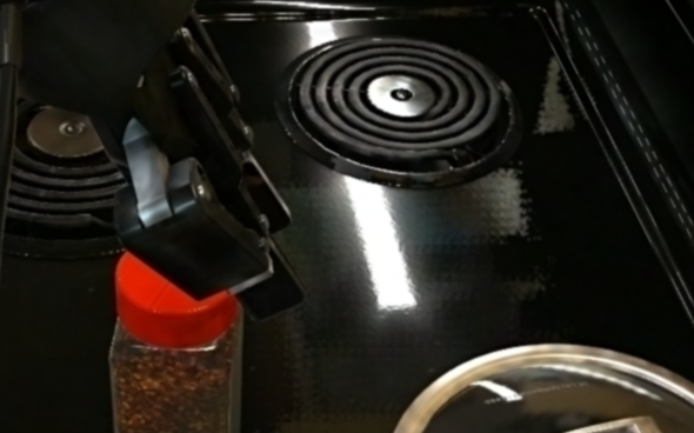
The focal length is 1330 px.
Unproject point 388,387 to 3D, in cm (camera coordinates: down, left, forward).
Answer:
(9.9, -2.4, 76.8)

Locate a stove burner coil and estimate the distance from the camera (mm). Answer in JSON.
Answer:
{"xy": [413, 120], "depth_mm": 953}

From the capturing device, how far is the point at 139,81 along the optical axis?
397mm

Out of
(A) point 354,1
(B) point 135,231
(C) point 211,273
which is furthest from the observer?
(A) point 354,1

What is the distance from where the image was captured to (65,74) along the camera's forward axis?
0.389 meters

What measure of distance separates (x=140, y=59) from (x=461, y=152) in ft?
1.867

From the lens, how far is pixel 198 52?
17.79 inches

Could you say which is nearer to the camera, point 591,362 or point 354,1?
point 591,362

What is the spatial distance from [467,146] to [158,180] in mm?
594

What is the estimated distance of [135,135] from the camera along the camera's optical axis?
40.5 centimetres

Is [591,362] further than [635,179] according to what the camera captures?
No

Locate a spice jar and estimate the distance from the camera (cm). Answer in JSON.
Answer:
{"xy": [195, 401], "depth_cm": 63.1}

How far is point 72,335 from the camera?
30.76 inches

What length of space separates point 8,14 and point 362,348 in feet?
1.531

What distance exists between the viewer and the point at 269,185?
0.504m

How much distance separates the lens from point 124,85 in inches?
15.51

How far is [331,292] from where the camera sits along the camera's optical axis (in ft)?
2.704

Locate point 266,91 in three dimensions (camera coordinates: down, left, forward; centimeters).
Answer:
(-9.2, 5.9, 98.0)

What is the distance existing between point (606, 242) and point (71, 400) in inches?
14.25
